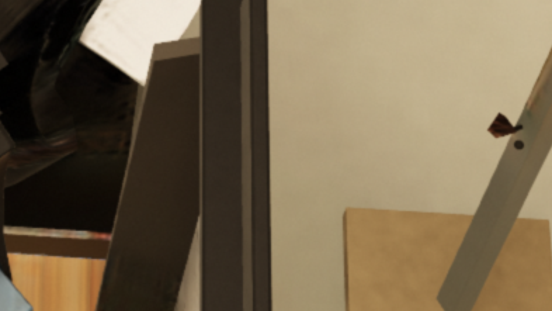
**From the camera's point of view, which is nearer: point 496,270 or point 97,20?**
point 97,20

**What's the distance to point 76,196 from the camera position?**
6 ft

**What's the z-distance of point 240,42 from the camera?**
4 ft

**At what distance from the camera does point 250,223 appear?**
4 ft

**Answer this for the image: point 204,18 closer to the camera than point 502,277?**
yes

